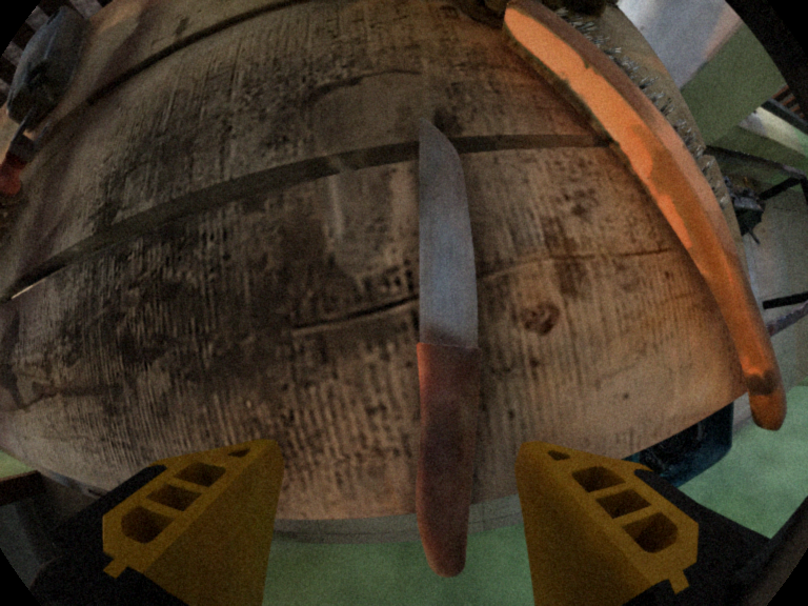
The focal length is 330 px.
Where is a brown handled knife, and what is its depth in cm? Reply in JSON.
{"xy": [451, 443], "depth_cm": 10.0}
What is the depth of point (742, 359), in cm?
9.5
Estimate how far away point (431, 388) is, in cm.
10.2
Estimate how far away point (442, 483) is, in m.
0.099
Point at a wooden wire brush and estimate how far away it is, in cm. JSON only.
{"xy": [660, 167], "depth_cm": 9.7}
